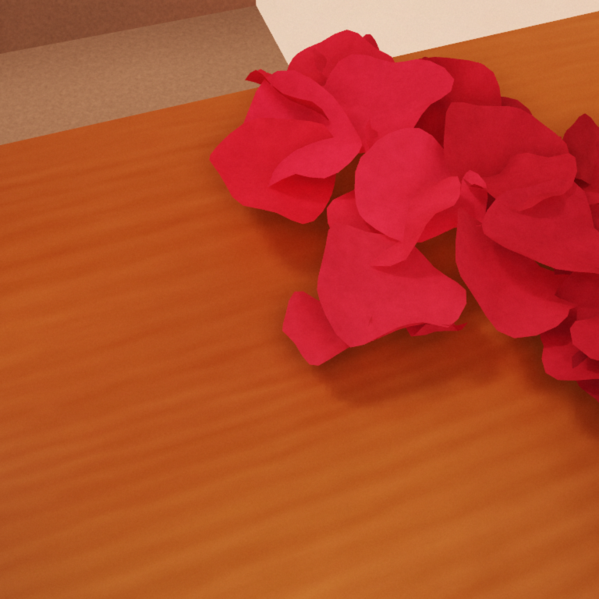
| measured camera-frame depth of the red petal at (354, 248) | 0.23 meters |
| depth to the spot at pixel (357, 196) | 0.25 meters |
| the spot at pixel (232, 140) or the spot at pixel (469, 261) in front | the spot at pixel (469, 261) |
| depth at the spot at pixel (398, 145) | 0.25 meters |
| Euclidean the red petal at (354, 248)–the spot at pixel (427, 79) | 0.07 meters |
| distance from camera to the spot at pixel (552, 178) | 0.24 meters |
